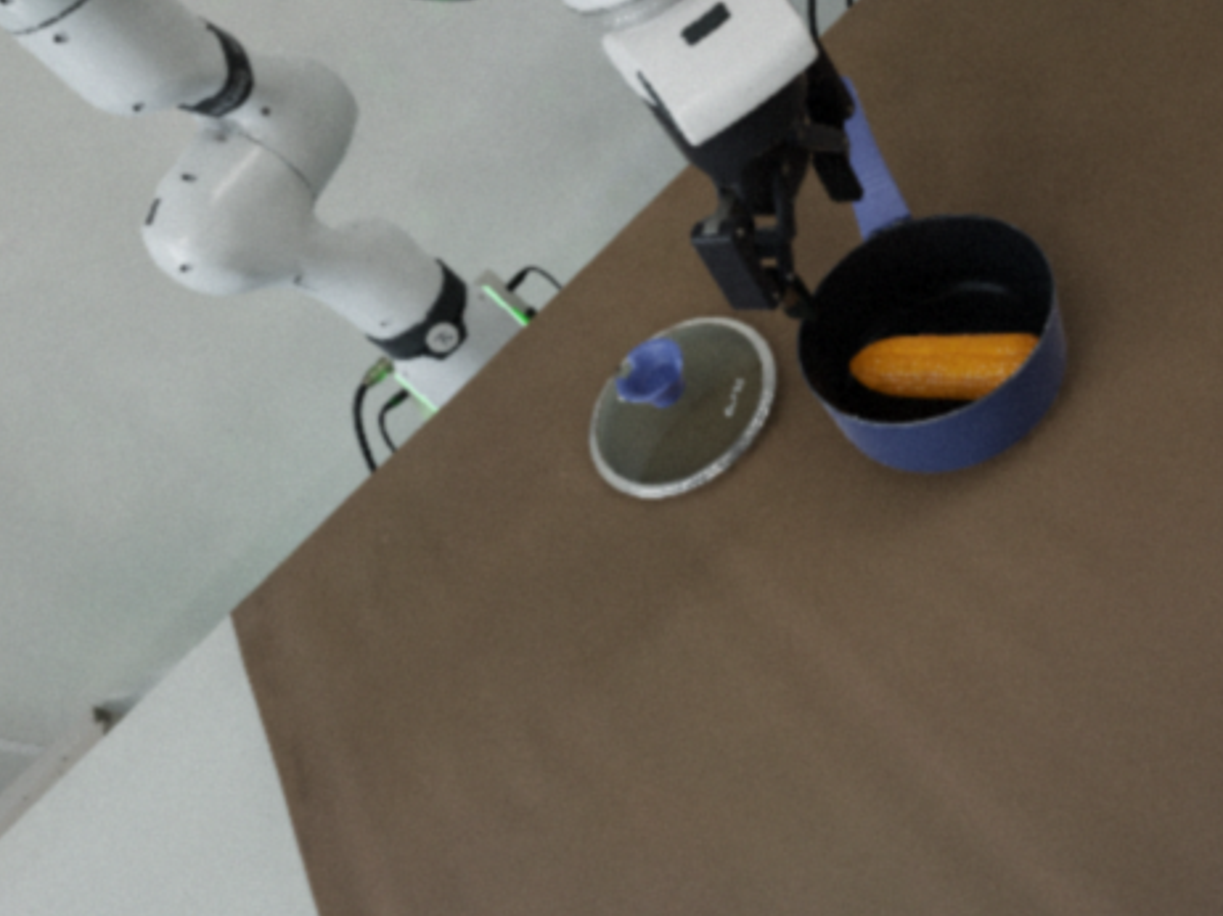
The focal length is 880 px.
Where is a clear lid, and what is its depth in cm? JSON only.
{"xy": [721, 371], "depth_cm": 70.6}
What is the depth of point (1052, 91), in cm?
73.4
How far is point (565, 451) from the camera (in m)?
0.780
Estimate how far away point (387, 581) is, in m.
0.799
